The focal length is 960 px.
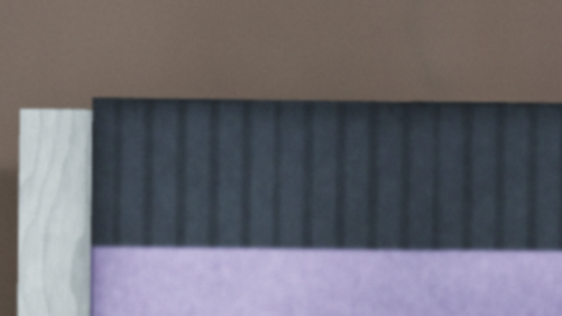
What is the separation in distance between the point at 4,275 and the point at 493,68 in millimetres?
169

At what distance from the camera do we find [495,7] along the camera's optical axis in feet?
1.014

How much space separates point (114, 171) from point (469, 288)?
0.270 ft

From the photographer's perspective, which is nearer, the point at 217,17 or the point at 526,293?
the point at 526,293

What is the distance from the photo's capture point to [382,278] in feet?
0.701

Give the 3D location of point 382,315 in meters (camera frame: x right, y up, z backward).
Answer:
(0.022, -0.034, -0.214)

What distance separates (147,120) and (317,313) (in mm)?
56

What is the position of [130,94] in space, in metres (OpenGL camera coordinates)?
(-0.048, 0.020, -0.304)

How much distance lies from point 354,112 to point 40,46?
13.1cm

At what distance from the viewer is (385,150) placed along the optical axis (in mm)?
213

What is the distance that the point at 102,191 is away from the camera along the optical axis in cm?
21.0

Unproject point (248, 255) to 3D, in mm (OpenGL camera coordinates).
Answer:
(-7, -21, -212)

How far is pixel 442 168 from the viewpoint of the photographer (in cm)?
21.4

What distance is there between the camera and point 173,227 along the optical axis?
211 millimetres

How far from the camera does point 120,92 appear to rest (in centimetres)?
30.4

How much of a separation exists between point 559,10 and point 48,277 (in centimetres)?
18.5

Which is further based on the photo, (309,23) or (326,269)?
(309,23)

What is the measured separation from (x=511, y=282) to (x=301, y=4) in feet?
0.415

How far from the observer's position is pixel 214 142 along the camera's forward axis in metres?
0.211

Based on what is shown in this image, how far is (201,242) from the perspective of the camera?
21.2cm

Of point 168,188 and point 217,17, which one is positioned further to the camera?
point 217,17
